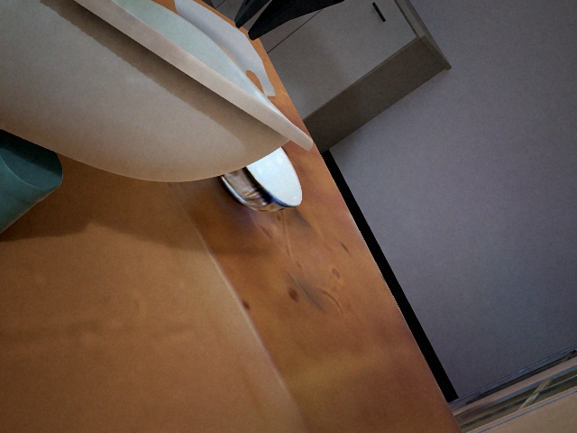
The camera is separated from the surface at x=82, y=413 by 0.324 metres.
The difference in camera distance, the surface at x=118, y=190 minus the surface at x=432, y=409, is -0.276 metres.
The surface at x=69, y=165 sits 0.425 metres from the camera.
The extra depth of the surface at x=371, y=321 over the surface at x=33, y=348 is 0.403 metres.
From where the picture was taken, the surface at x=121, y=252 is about 0.420 metres away.
